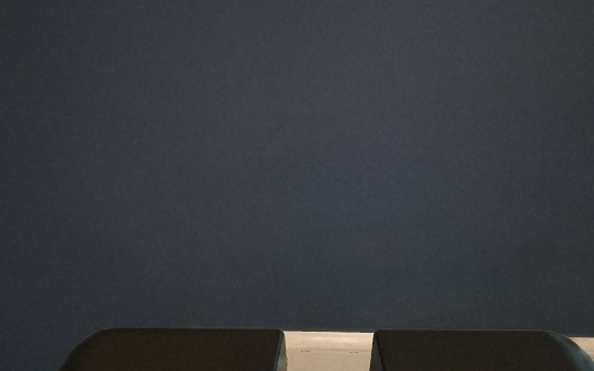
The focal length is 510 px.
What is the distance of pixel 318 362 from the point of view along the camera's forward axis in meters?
0.167

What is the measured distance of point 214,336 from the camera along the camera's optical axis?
4.9cm

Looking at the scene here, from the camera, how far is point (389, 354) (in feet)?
0.151

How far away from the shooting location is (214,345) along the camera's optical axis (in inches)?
1.87

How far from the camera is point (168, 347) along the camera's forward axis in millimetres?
48

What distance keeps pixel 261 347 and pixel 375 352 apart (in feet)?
0.036

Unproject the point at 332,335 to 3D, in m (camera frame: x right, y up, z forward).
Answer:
(0.012, -0.050, 0.171)

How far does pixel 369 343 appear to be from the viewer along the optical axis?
0.168m

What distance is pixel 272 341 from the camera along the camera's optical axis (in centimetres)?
4.8

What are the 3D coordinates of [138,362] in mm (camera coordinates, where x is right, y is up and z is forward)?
(-14, -16, 46)

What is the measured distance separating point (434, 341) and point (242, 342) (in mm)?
18

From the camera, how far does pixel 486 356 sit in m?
0.045

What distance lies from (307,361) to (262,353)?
0.419 feet

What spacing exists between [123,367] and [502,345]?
0.034 m

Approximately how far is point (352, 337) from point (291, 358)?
2.1 centimetres

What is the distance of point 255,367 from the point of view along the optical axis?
0.148 feet

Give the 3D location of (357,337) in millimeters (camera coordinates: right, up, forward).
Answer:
(20, -51, 170)
